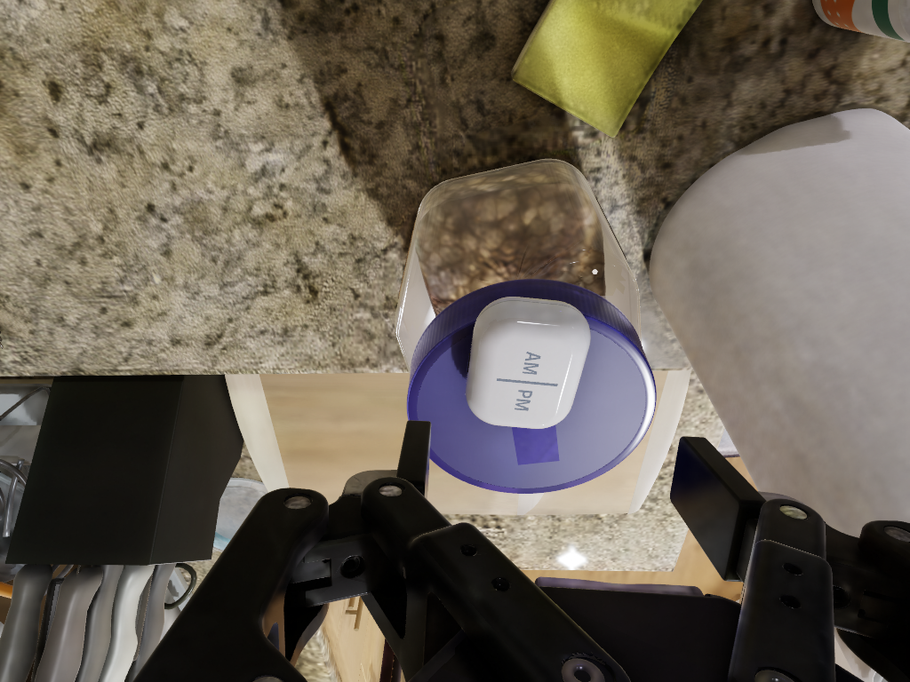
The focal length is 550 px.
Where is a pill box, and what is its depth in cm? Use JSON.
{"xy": [527, 370], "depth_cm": 21.1}
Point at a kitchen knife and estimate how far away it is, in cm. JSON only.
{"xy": [80, 590], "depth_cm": 46.3}
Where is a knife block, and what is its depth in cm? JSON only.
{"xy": [160, 438], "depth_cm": 49.7}
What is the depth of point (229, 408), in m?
0.610
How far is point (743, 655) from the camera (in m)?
0.074
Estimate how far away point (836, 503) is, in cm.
18.7
